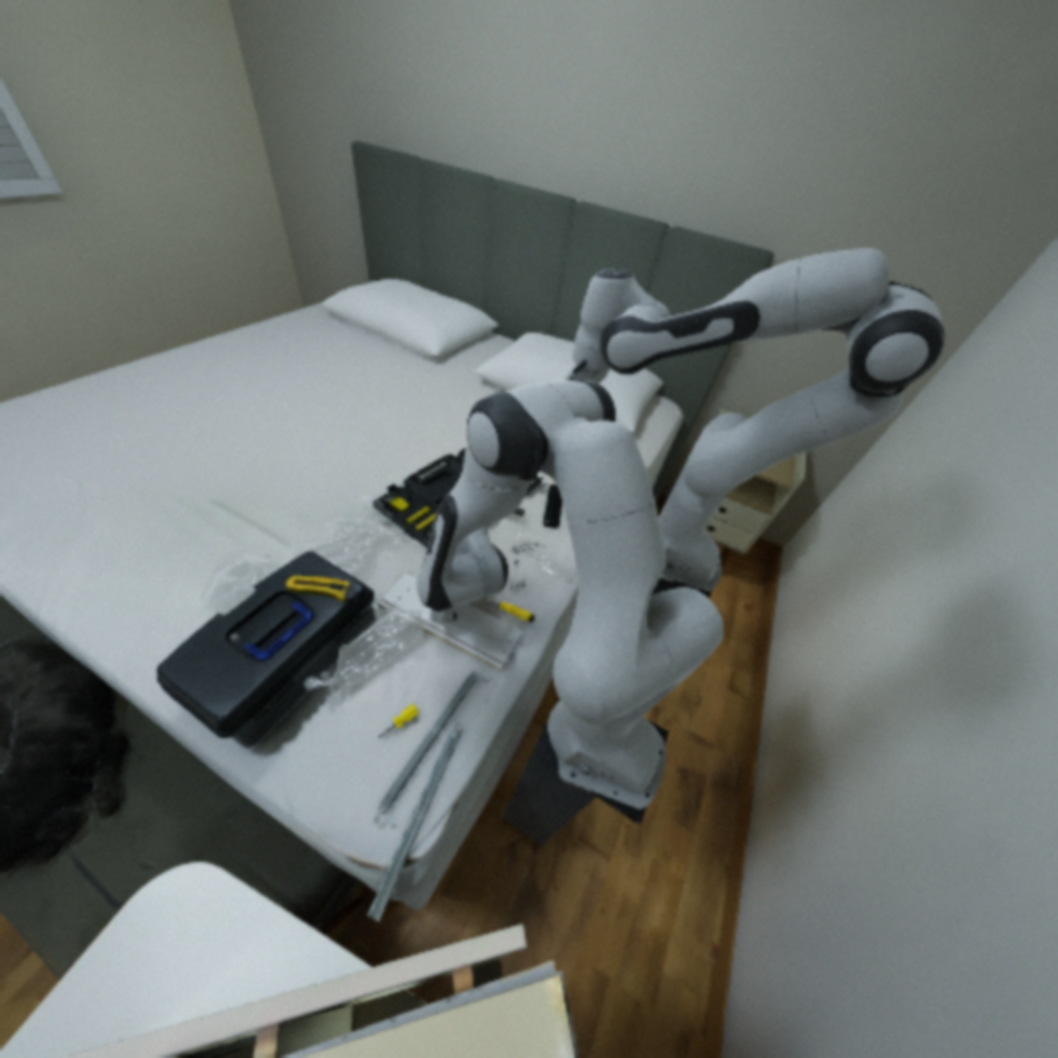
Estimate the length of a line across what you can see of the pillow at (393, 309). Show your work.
Real span ≈ 65.9 cm
Endpoints: (343, 291), (472, 338)
Span in the image = √((472 - 343)² + (338 - 291)²) = 137 px
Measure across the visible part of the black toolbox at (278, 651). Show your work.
Real span ≈ 20.3 cm
Endpoints: (234, 607), (306, 679)
Span in the image = √((306 - 234)² + (679 - 607)²) = 102 px
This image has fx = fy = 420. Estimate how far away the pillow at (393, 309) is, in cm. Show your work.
Distance from the camera = focal length × real span / span in the image = 420 × 65.9 / 137 = 202.0 cm
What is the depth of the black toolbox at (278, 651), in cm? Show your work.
Distance from the camera = focal length × real span / span in the image = 420 × 20.3 / 102 = 83.6 cm
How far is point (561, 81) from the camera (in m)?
1.552
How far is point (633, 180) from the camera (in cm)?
162.1
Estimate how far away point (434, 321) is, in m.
1.899
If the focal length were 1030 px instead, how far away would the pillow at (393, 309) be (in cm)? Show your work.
Distance from the camera = focal length × real span / span in the image = 1030 × 65.9 / 137 = 495.5 cm
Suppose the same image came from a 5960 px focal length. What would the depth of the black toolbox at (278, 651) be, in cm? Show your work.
Distance from the camera = focal length × real span / span in the image = 5960 × 20.3 / 102 = 1186.2 cm
